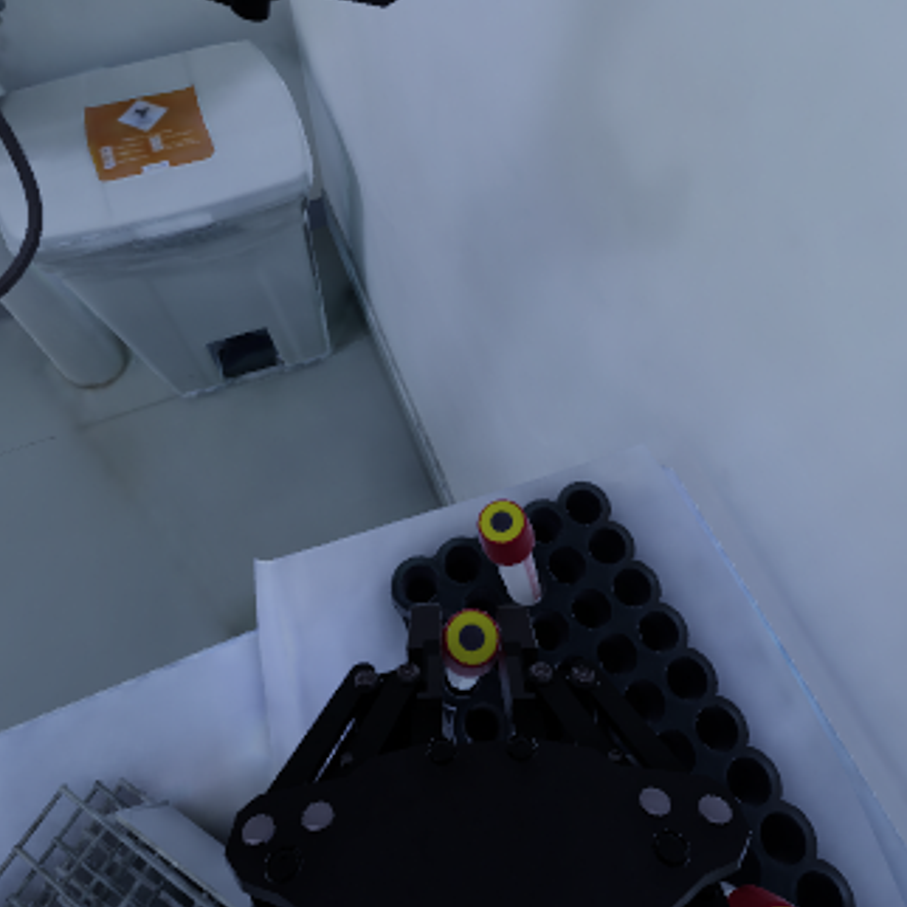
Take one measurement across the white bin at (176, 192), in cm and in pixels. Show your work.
Physical span ≈ 51.4 cm
Edge pixels: (137, 62), (213, 388)
Span in pixels = sqrt((213 - 137)^2 + (388 - 62)^2) = 335 px
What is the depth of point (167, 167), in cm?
78.2
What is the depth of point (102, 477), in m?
1.114
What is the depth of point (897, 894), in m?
0.216
